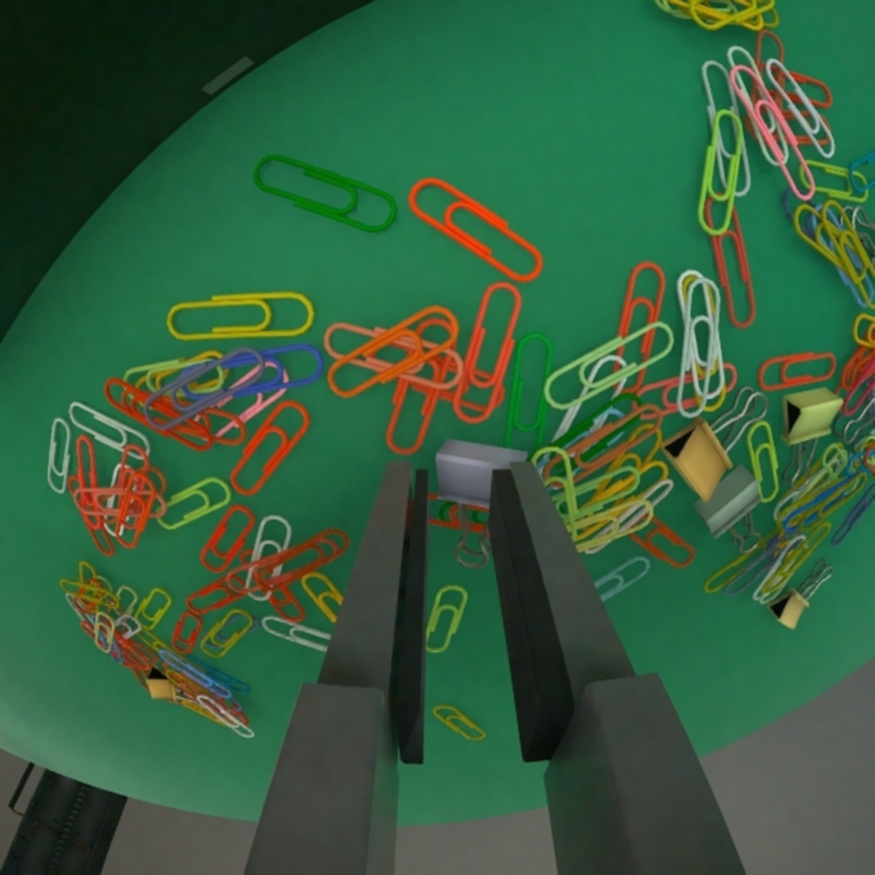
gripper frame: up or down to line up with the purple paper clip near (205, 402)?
Up
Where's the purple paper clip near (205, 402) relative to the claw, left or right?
Left
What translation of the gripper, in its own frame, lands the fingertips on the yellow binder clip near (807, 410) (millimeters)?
Right: 83 mm, up: 14 mm and forward: 9 mm
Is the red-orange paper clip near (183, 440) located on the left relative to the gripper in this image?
Yes
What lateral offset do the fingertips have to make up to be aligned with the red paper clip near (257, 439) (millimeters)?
Left: 42 mm
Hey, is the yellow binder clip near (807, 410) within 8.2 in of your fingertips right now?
Yes
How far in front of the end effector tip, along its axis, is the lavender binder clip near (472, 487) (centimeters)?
~1.0 cm
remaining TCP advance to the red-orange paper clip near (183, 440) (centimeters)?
~1.3 cm
